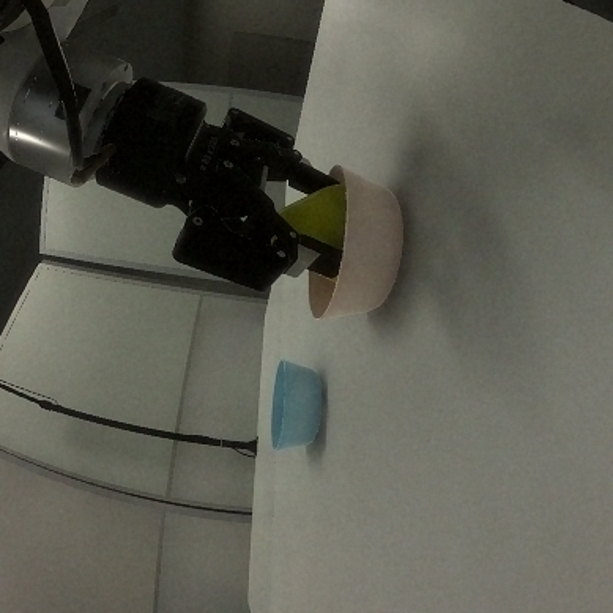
between the blue bowl located at [303, 401] and the pink bowl located at [366, 252] which is further from camera
The blue bowl.

between the spot at pixel [123, 254] and the spot at pixel [522, 153] which is further from camera
The spot at pixel [123, 254].

between the spot at pixel [407, 397] and the spot at pixel [90, 334] which is further from camera
The spot at pixel [90, 334].

What's the camera's distance to the spot at pixel [579, 237]?
About 9.0 cm.

For this image, determine the depth of the spot at pixel [511, 520].
About 10.2 cm.

Find the distance between the spot at pixel [544, 528] and the camera.
About 8.5 cm.

